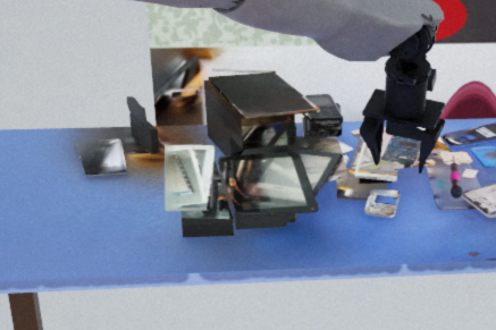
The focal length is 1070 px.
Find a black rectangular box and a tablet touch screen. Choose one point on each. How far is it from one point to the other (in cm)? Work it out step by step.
Black rectangular box: pixel (260, 86), depth ≈ 163.5 cm
Tablet touch screen: pixel (244, 180), depth ≈ 149.2 cm
Offset in the image plane ≈ 15.9 cm
Depth offset = 163.5 - 149.2 = 14.3 cm
Distance = √(offset in the image plane² + depth offset²) = √(15.9² + 14.3²) = 21.4 cm
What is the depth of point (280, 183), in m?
1.490
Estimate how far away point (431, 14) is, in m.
1.370
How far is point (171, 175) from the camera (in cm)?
149.7
